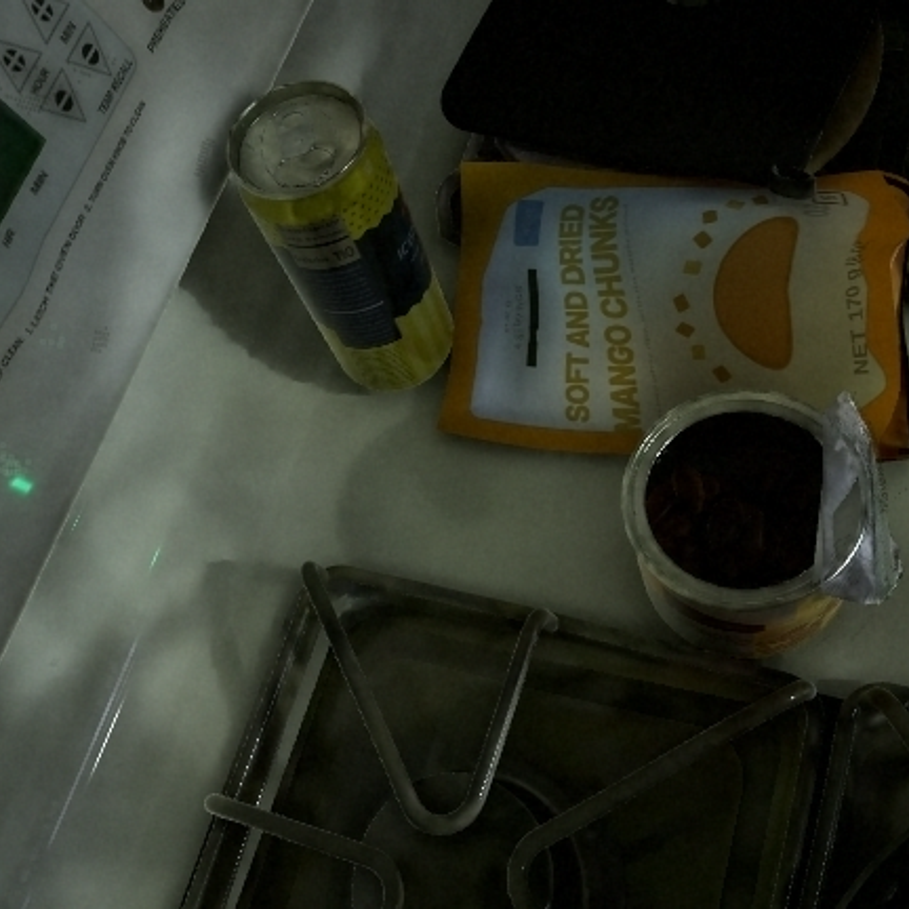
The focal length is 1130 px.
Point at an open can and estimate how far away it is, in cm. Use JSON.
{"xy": [821, 590], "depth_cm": 38.5}
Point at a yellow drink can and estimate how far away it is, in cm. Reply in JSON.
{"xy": [280, 169], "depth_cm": 40.8}
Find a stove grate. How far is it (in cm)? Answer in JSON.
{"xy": [226, 806], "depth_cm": 42.0}
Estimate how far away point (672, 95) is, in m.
0.497
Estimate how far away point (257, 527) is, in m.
0.512
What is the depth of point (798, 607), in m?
0.388
